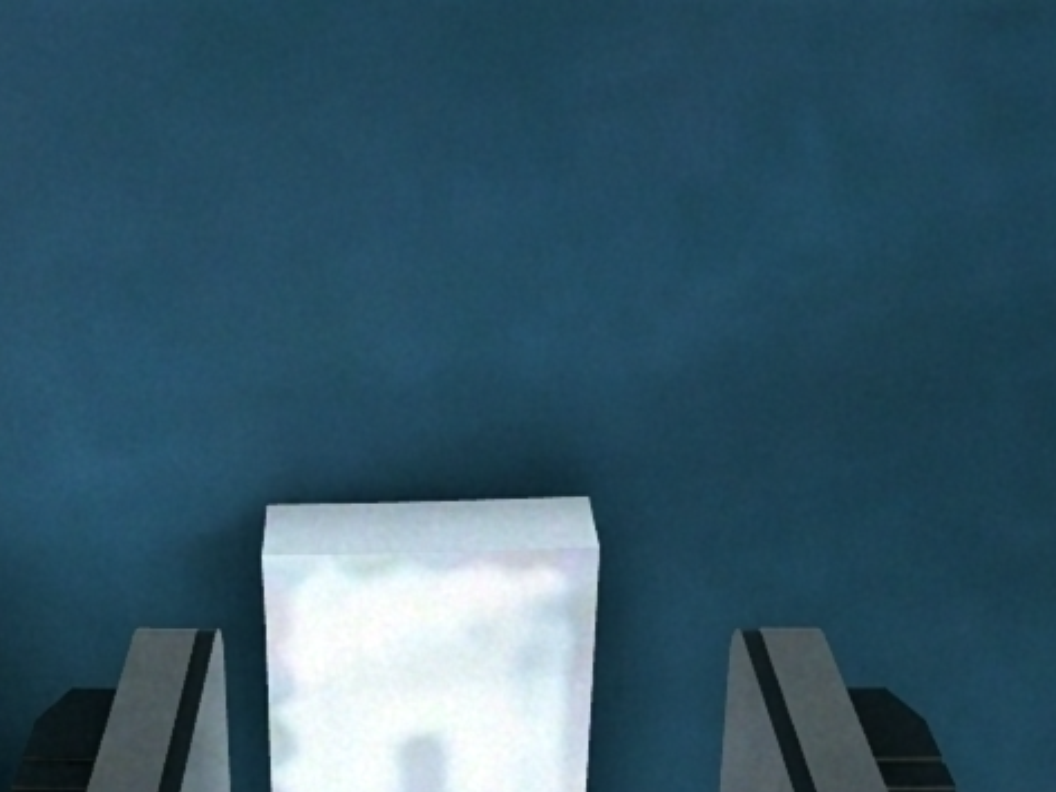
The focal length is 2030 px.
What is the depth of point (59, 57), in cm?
17.9
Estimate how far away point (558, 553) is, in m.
0.187
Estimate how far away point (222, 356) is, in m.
0.191
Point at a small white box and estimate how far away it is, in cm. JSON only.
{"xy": [448, 607], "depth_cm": 18.9}
